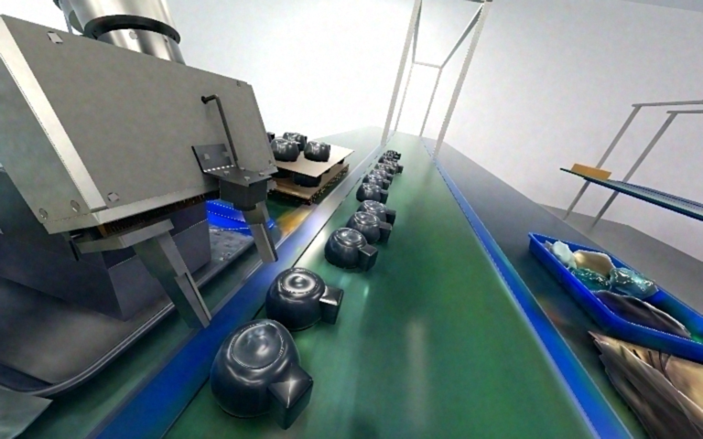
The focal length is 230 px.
Q1. How far off is the spot at pixel (492,301) from whoever took this picture (inches)? Return JSON.
A1. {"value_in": 16.3}

Q2. How far off is the spot at pixel (467,254) from whoever took this picture (inches)? Return JSON.
A2. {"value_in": 21.6}

Q3. How far off is the spot at pixel (34,329) from whoever took this picture (inches)? Return JSON.
A3. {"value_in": 8.9}

Q4. How far off is the spot at pixel (119,161) from whoever took this picture (inches)? Return JSON.
A4. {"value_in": 4.5}

